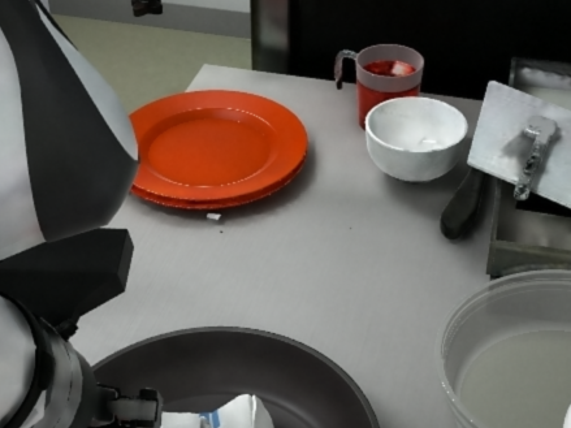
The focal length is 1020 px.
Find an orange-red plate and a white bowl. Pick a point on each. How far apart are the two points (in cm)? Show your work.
Orange-red plate: at (194, 158), depth ≈ 133.5 cm
White bowl: at (425, 145), depth ≈ 136.1 cm
Gap across the image ≈ 30.7 cm
Depth gap = 136.1 - 133.5 = 2.6 cm
Total distance = √(gap across the image² + depth gap²) = √(30.7² + 2.6²) = 30.8 cm
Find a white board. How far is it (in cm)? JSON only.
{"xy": [523, 128], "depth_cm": 122.4}
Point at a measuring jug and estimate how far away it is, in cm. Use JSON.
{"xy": [373, 68], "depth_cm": 142.5}
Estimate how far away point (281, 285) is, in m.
1.15
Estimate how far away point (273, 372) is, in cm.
101.4
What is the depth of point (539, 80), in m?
1.40
